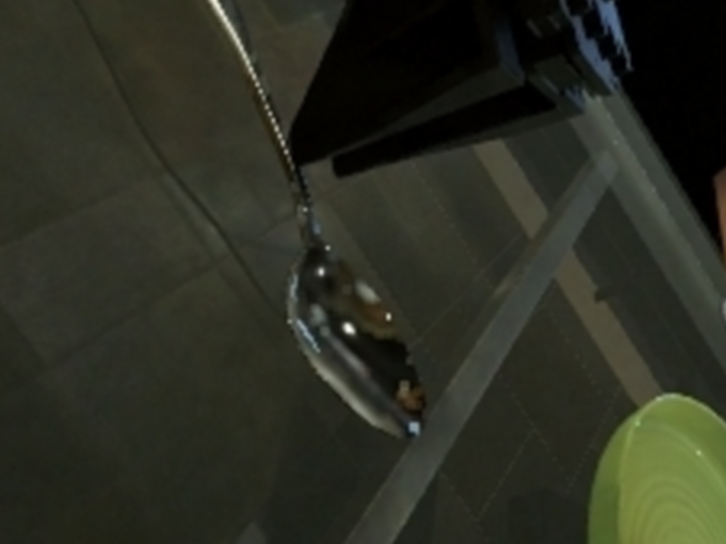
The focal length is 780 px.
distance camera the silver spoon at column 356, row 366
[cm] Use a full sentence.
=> The distance between the lens and the silver spoon at column 356, row 366 is 25.4 centimetres.
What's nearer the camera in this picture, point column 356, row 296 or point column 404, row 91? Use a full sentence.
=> Measured from the camera, the closer of point column 356, row 296 and point column 404, row 91 is point column 404, row 91.
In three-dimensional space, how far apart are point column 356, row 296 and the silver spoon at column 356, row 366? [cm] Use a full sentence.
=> The 3D distance between point column 356, row 296 and the silver spoon at column 356, row 366 comes to 2.6 centimetres.
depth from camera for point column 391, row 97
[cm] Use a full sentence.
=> Seen from the camera, point column 391, row 97 lies at a depth of 22.8 centimetres.
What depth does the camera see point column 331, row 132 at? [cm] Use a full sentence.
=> The range from the camera to point column 331, row 132 is 24.0 centimetres.
